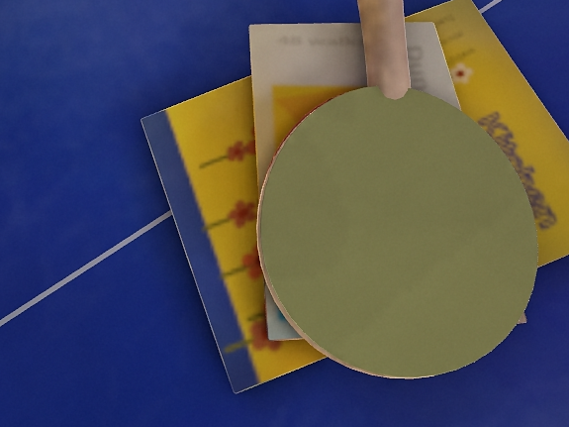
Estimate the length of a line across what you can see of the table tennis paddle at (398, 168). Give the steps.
Actual size ≈ 14.5 cm
Endpoints: (257, 245), (478, 125)
Size in the image = √((478 − 257)² + (245 − 125)²) = 251 px
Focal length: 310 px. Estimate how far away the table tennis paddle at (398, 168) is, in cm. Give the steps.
Distance = focal length × actual size / size in the image = 310 × 14.5 / 251 = 17.9 cm
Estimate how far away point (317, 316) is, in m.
0.162
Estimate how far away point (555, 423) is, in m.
0.190
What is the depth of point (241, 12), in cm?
26.2
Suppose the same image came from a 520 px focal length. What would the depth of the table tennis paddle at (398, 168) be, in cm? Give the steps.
Distance = focal length × actual size / size in the image = 520 × 14.5 / 251 = 30.0 cm
